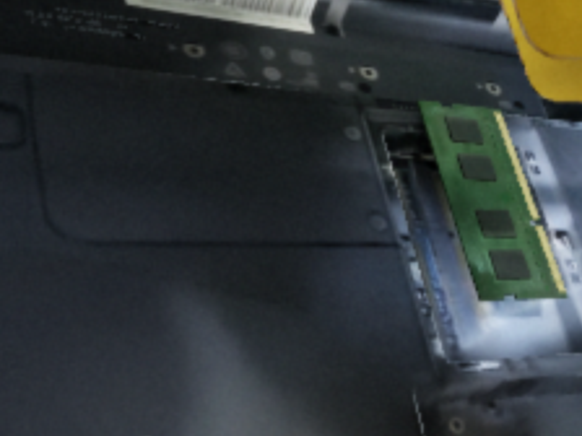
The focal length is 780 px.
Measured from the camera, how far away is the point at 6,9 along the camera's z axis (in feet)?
0.757

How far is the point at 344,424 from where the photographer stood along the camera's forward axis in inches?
6.80

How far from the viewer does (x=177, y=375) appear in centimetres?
16.9

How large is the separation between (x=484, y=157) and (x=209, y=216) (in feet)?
0.285

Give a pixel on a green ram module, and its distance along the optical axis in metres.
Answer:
(505, 237), 0.216 metres

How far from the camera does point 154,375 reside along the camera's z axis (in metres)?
0.168

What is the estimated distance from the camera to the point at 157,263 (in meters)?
0.182

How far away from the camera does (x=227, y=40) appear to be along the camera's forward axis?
0.821ft

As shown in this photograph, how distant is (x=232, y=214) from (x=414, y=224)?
5.6cm

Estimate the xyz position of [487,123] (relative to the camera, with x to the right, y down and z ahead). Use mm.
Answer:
(61, -29, 241)

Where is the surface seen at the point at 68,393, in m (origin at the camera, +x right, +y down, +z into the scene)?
(-0.042, 0.035, 0.161)

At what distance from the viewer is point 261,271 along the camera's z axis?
0.189 meters

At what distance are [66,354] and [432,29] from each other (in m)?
0.176

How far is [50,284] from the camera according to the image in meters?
0.172
